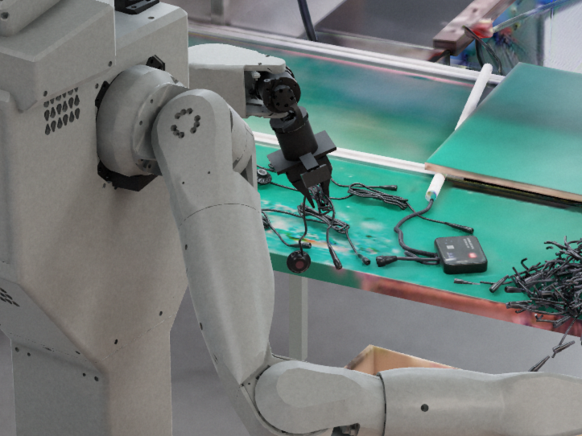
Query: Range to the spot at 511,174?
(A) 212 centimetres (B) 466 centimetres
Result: B
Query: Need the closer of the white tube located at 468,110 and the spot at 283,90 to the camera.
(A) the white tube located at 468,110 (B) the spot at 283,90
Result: B
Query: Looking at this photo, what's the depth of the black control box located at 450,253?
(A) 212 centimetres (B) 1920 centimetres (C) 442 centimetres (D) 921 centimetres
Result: C
